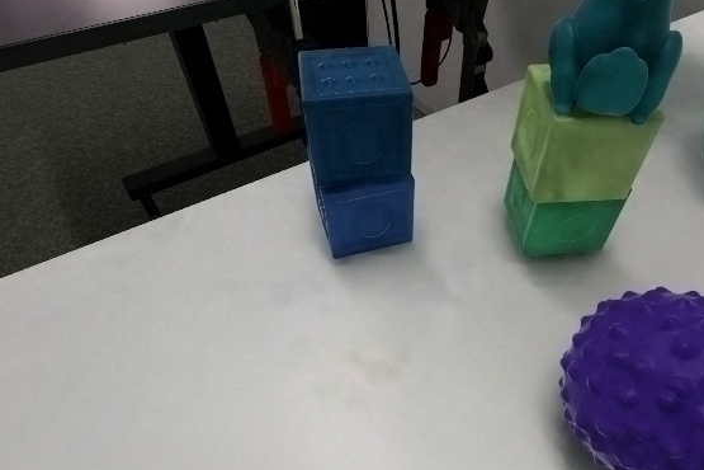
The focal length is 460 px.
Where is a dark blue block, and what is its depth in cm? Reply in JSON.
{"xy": [343, 103], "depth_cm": 22.3}
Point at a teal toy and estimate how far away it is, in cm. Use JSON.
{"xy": [598, 71], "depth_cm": 19.4}
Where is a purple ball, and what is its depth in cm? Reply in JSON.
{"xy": [703, 423], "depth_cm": 15.4}
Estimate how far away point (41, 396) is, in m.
0.23
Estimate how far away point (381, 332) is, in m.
0.26
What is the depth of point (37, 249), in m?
1.14
